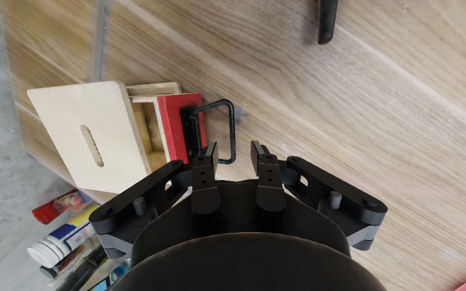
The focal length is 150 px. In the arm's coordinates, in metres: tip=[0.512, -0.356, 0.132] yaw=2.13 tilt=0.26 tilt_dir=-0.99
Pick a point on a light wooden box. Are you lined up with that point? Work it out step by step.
Light wooden box: pixel (102, 121)
Spot straight below the gripper: (248, 127)
Gap right in the picture ≈ -0.155 m
Gap up in the picture ≈ 0.029 m
Picture right, in the arm's axes = (cos(yaw), sin(yaw)) = (cos(2.13), sin(2.13)) = (-0.531, 0.848)
Picture up, in the arm's axes = (-sin(yaw), cos(yaw)) = (-0.848, -0.531)
Move = gap right × picture right + gap up × picture up = -0.155 × (-0.531, 0.848) + 0.029 × (-0.848, -0.531) = (0.058, -0.147) m
Goal = tip + move = (0.512, -0.356) + (0.058, -0.147) = (0.570, -0.503) m
Length of the move = √(0.058² + (-0.147)²) = 0.158 m
Lined up (within 0.02 m)? 0.158 ≥ 0.02, so no
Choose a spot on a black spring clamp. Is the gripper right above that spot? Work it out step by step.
Black spring clamp: pixel (327, 29)
Spot straight below the gripper: (248, 127)
Gap right in the picture ≈ 0.084 m
Gap up in the picture ≈ 0.116 m
Picture right, in the arm's axes = (cos(yaw), sin(yaw)) = (cos(2.13), sin(2.13)) = (-0.531, 0.848)
Picture up, in the arm's axes = (-sin(yaw), cos(yaw)) = (-0.848, -0.531)
Move = gap right × picture right + gap up × picture up = 0.084 × (-0.531, 0.848) + 0.116 × (-0.848, -0.531) = (-0.143, 0.010) m
Goal = tip + move = (0.512, -0.356) + (-0.143, 0.010) = (0.369, -0.346) m
Length of the move = √((-0.143)² + 0.010²) = 0.143 m
Lined up (within 0.02 m)? 0.143 ≥ 0.02, so no
